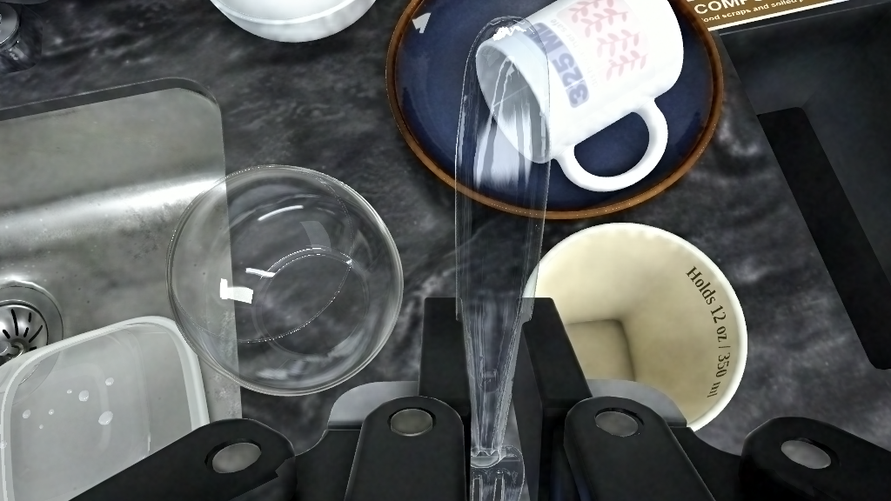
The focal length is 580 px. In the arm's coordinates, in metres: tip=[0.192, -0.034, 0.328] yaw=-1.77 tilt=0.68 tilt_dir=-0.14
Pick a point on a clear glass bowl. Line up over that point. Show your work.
Clear glass bowl: at (280, 325)
Going straight down, the gripper lands at: (478, 426)
Offset right in the picture ≈ -0.120 m
Offset up in the picture ≈ 0.059 m
Picture right, in the arm's axes = (cos(yaw), sin(yaw)) = (cos(-1.77), sin(-1.77)) = (-0.198, -0.980)
Picture up, in the arm's axes = (-sin(yaw), cos(yaw)) = (0.980, -0.198)
Move = offset right × picture right + offset up × picture up = -0.120 × (-0.198, -0.980) + 0.059 × (0.980, -0.198) = (0.082, 0.106) m
New position = tip + move = (0.192, -0.034) + (0.082, 0.106) = (0.274, 0.072) m
Length of the move = √(0.082² + 0.106²) = 0.134 m
Already lined up (within 0.02 m)? 0.134 ≥ 0.02, so no
